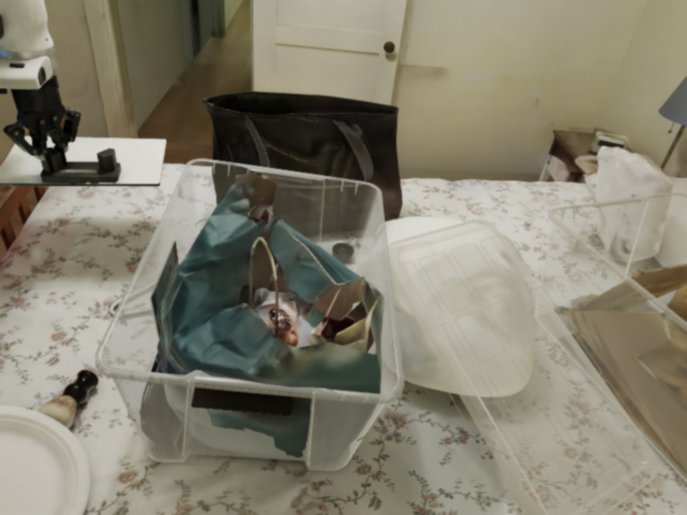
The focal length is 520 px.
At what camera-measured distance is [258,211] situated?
807 millimetres

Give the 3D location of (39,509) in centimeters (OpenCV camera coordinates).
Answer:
(-40.9, 33.9, 69.9)

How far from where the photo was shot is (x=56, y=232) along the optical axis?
47.37 inches

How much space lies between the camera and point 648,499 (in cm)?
82.9

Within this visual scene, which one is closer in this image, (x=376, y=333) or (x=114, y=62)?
(x=376, y=333)

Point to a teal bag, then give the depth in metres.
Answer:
(299, 291), 0.761 metres

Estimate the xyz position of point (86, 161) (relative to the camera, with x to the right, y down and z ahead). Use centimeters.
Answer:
(-53.0, -19.8, 106.8)

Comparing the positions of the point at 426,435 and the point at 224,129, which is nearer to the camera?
the point at 426,435

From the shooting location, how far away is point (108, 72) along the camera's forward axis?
261.3 cm

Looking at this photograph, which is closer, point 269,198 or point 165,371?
point 165,371

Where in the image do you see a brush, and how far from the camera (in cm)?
(84, 383), 85.6 cm

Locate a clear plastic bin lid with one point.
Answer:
(517, 403)

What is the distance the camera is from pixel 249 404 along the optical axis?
63.8 cm

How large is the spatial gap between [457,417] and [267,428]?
1.198 ft

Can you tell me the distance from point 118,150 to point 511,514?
1021mm

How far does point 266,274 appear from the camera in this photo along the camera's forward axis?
84.5 cm

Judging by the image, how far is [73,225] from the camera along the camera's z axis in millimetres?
1229

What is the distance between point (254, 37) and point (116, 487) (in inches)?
86.53

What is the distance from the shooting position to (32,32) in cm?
83.0

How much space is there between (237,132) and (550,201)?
0.952 m
